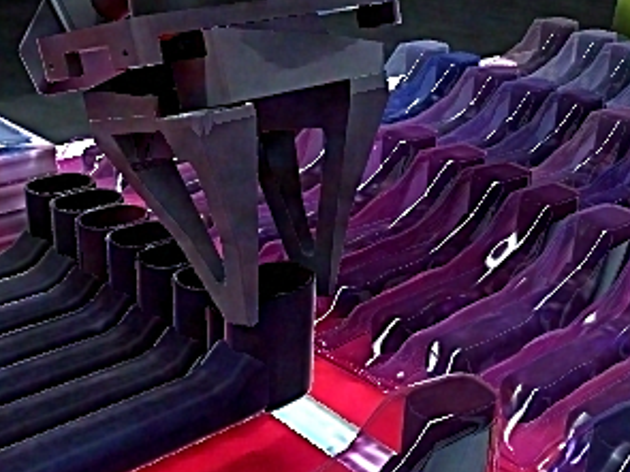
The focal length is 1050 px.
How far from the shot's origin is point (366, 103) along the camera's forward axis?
13.68 inches

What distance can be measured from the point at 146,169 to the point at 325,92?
64mm

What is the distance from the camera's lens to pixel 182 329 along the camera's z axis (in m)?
0.428

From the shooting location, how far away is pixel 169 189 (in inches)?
14.06

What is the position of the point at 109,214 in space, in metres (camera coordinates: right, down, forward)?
(-0.092, -0.009, 0.491)

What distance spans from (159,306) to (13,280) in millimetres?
85

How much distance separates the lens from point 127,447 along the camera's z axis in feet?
1.105

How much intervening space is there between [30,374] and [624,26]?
823 millimetres

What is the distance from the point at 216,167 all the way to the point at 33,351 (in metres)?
0.161

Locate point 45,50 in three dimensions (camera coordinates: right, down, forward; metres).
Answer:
(-0.082, -0.057, 0.338)

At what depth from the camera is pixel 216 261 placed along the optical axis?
357 mm

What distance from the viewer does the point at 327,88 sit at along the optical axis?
349mm

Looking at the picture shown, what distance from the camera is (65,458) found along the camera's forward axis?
1.069 feet

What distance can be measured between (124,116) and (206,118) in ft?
0.133

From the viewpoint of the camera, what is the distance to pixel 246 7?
31.7 cm

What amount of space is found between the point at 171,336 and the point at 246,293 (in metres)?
0.097

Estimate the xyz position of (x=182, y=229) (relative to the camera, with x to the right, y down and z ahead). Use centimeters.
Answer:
(-4.3, -0.2, 35.5)

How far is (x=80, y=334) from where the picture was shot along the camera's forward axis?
0.448m
